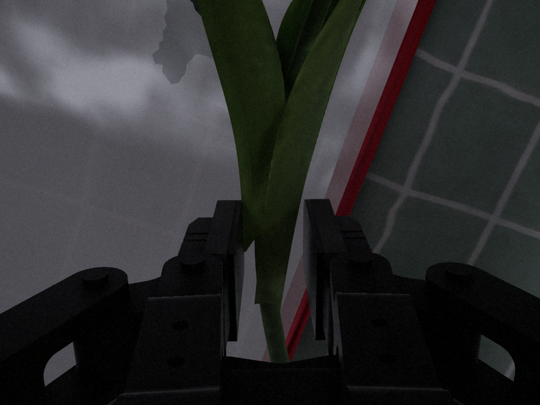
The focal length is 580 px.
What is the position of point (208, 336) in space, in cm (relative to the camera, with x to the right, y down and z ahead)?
(-0.9, 2.0, 8.4)

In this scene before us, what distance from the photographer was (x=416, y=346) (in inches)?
3.20

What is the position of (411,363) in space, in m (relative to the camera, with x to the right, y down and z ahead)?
(0.019, 0.022, 0.078)

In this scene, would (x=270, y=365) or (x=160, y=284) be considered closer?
(x=270, y=365)

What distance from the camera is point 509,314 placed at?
0.322 ft

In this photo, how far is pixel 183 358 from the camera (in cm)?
7.9

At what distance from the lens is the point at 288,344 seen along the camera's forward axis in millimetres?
237

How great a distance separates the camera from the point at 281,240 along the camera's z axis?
0.15 metres

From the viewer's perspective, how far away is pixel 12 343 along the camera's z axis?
92 millimetres

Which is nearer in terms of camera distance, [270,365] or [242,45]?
[270,365]

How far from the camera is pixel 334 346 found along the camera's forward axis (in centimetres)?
10.0

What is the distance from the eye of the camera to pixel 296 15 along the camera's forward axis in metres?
0.14

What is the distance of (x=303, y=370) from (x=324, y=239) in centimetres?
4.8

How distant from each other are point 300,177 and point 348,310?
0.06 meters

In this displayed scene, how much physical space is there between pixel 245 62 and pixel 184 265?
0.175ft

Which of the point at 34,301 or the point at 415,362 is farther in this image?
the point at 34,301
